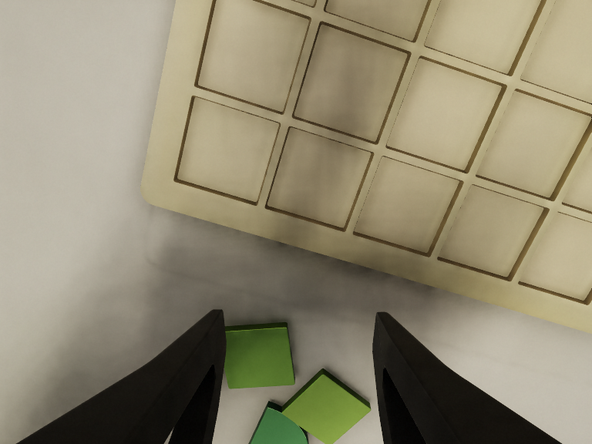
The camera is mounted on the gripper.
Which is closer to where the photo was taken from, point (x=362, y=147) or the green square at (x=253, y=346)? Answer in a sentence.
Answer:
Of point (x=362, y=147) and the green square at (x=253, y=346), the lower depth value goes to point (x=362, y=147).
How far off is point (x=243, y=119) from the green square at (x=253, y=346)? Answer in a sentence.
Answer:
The segment joining the green square at (x=253, y=346) and point (x=243, y=119) has a length of 8.2 centimetres.
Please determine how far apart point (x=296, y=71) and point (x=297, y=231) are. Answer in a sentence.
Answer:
As the crow flies, point (x=296, y=71) to point (x=297, y=231) is 4.9 centimetres.
